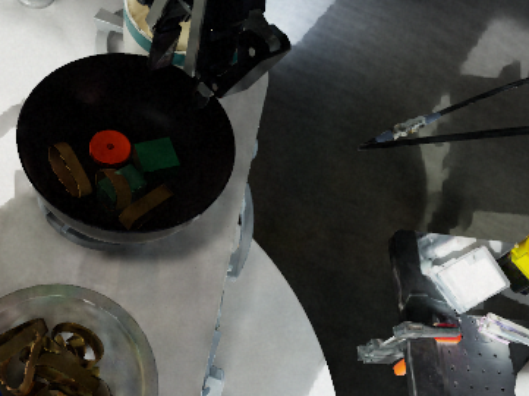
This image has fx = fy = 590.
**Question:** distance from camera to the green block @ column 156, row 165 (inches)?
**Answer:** 20 inches.

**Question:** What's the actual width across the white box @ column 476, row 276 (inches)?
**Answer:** 3 inches.

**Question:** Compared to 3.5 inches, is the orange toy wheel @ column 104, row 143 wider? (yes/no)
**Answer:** No.

